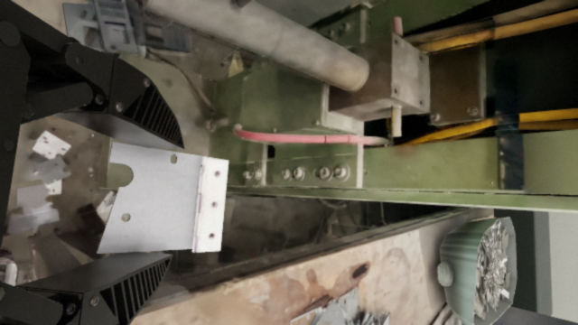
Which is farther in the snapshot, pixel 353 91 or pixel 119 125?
pixel 353 91

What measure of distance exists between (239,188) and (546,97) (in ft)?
2.323

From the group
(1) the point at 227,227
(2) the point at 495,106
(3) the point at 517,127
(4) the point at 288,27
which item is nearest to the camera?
(4) the point at 288,27

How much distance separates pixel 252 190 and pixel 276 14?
0.571 metres

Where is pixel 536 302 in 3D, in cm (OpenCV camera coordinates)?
(94.9, 53.9, 120.5)

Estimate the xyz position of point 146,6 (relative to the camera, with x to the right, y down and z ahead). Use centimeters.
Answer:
(-12.9, -14.1, 28.4)

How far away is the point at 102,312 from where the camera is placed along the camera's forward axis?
4.57 inches

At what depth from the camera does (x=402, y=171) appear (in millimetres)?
522

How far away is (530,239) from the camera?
4.040 feet

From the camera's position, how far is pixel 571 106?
1.364 feet

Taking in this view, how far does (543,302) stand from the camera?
1.276m

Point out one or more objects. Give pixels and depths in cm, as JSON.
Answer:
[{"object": "white hinge", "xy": [211, 216], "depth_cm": 19.5}, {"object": "grey metal plate", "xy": [154, 215], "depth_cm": 17.6}]

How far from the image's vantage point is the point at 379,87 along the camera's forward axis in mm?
443

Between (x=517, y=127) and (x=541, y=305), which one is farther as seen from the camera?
(x=541, y=305)

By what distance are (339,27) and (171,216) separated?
56.1 cm

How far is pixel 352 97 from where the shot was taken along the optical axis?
47.6 centimetres

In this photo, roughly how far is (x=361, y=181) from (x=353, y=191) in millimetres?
57

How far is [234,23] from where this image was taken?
12.58 inches
